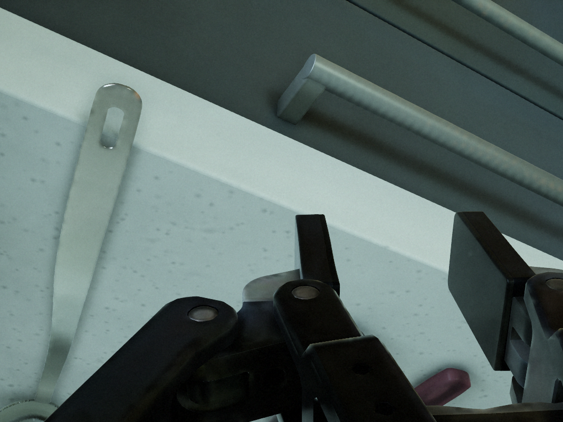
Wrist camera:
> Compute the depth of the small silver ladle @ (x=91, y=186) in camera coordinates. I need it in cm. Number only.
26
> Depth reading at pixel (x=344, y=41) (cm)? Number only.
40
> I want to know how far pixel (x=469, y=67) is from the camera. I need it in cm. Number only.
47
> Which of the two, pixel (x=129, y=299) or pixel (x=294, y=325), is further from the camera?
pixel (x=129, y=299)
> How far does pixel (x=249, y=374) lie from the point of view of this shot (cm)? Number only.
12
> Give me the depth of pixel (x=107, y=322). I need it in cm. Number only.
35
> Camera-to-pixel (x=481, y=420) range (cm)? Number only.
10
